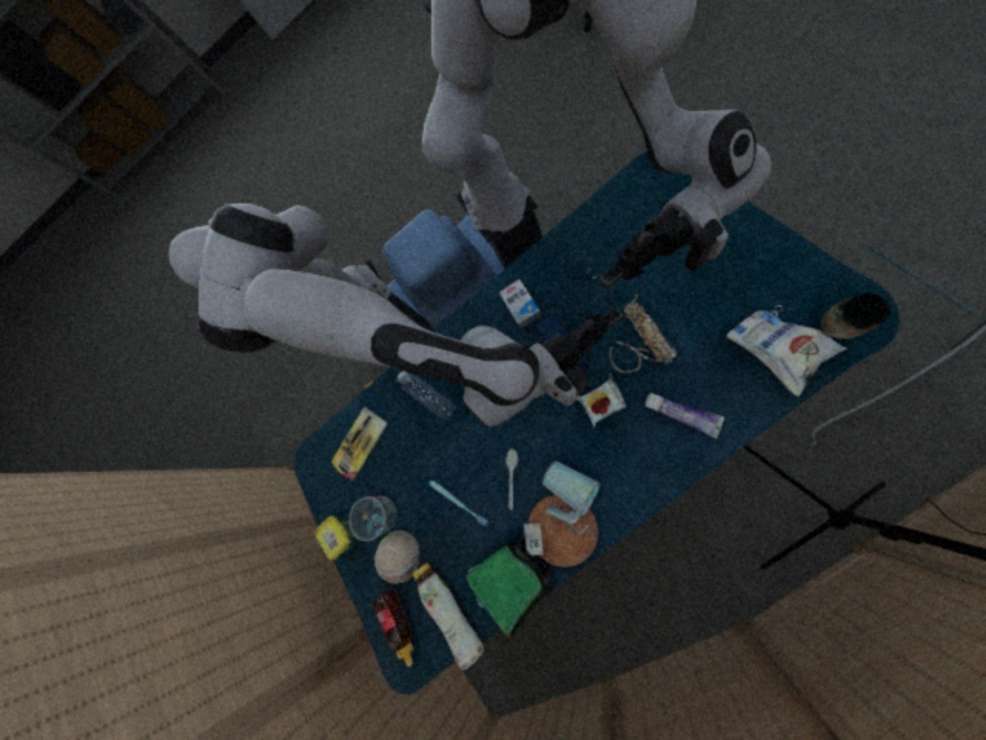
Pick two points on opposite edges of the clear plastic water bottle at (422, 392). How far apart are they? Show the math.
Real span ≈ 16.0 cm
Edges: (403, 378), (451, 413)
Span in pixels = √((451 - 403)² + (413 - 378)²) = 59 px
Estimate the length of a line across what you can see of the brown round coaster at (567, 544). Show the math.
Real span ≈ 15.5 cm
Edges: (528, 519), (595, 547)
Span in pixels = √((595 - 528)² + (547 - 519)²) = 73 px
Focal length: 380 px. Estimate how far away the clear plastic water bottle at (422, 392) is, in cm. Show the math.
Depth = focal length × real span / span in pixels = 380 × 16.0 / 59 = 103.1 cm
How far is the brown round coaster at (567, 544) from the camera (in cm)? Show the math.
Depth = focal length × real span / span in pixels = 380 × 15.5 / 73 = 80.7 cm
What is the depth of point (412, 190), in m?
2.201
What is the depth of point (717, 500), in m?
1.413
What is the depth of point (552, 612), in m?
1.487
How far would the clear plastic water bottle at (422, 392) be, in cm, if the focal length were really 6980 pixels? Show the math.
Depth = focal length × real span / span in pixels = 6980 × 16.0 / 59 = 1892.9 cm
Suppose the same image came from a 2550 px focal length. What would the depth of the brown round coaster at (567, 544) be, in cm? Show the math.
Depth = focal length × real span / span in pixels = 2550 × 15.5 / 73 = 541.4 cm
